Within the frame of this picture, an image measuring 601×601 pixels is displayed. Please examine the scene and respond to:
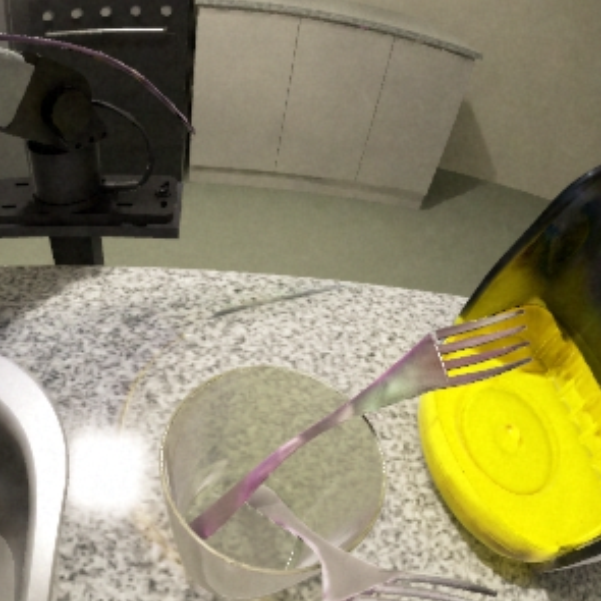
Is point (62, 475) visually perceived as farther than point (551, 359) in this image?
No

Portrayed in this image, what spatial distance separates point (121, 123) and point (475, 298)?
5.938 feet

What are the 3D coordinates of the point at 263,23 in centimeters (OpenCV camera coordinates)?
(-8.4, -106.3, 159.4)

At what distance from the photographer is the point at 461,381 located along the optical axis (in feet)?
0.485

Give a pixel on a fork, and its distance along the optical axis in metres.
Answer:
[430, 373], 0.157 metres

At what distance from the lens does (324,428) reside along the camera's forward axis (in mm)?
178

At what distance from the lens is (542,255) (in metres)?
0.312

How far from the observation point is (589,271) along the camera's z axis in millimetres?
314

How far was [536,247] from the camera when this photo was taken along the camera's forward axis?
11.93 inches

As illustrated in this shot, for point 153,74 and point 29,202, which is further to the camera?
point 153,74

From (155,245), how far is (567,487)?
5.378 ft

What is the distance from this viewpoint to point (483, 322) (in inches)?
5.94

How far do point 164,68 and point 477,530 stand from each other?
5.996ft

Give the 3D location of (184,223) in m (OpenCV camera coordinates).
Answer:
(-0.455, -0.319, 1.838)

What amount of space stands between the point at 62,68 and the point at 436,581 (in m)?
0.364

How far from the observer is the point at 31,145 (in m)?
0.335

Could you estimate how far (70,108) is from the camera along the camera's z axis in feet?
0.973

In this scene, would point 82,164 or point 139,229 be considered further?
point 139,229
